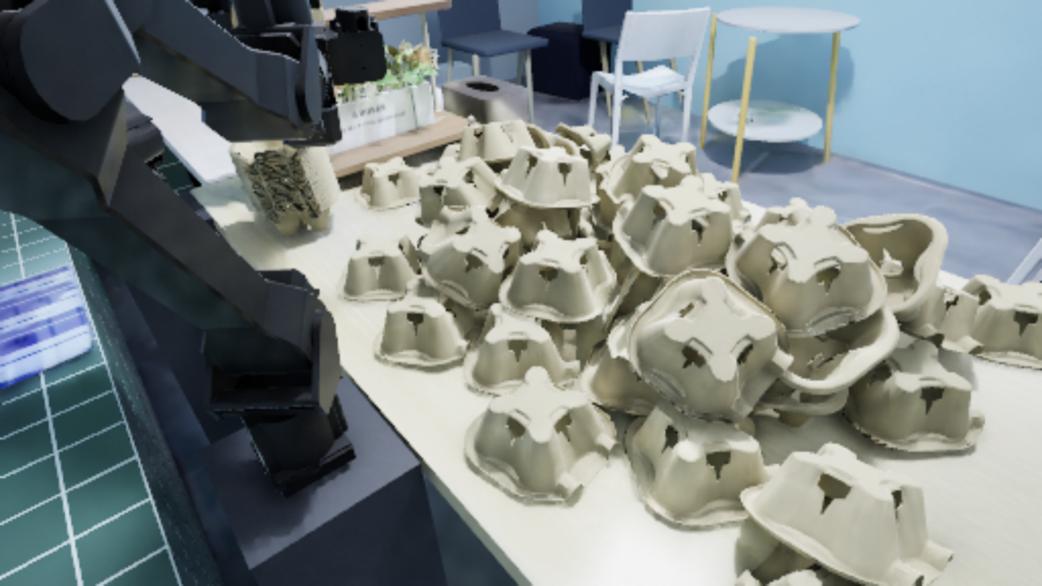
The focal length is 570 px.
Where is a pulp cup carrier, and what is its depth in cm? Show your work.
Pixel: (635, 232)
Opposite edges: (621, 244), (732, 216)
Apparent size = √((732 − 621)² + (244 − 216)²) = 114 px
Actual size ≈ 9.9 cm
Depth = focal length × actual size ÷ apparent size = 570 × 9.9 ÷ 114 = 49.5 cm
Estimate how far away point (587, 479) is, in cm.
44.8
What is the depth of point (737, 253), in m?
0.499
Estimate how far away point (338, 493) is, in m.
0.453
